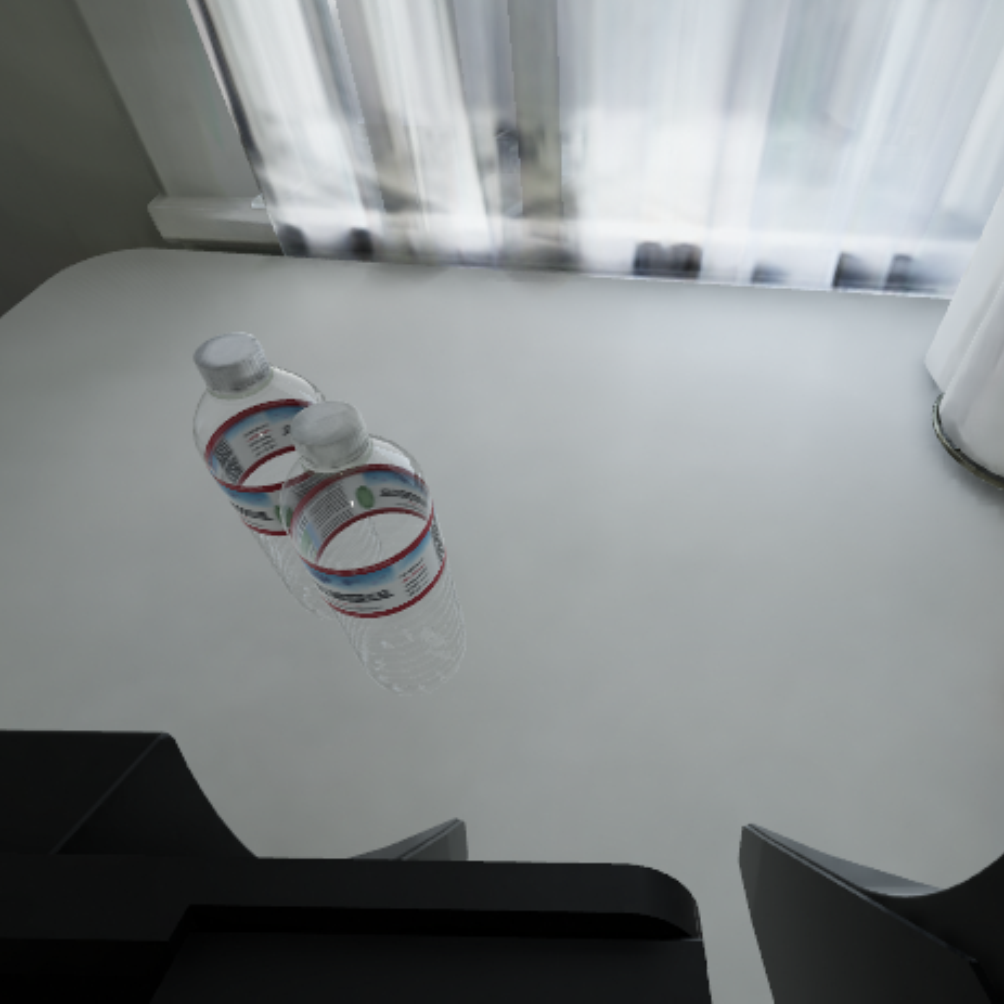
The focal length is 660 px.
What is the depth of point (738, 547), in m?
0.460
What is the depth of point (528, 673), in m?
0.399
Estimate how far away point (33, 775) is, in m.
0.047
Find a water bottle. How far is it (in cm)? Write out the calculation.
Position in the image: (413, 623)
Endpoints: (318, 590), (444, 548)
Size in the image = √((444 - 318)² + (590 - 548)²) = 133 px
Real size ≈ 6.0 cm
Depth = focal length × real size / size in the image = 660 × 6.0 / 133 = 29.8 cm
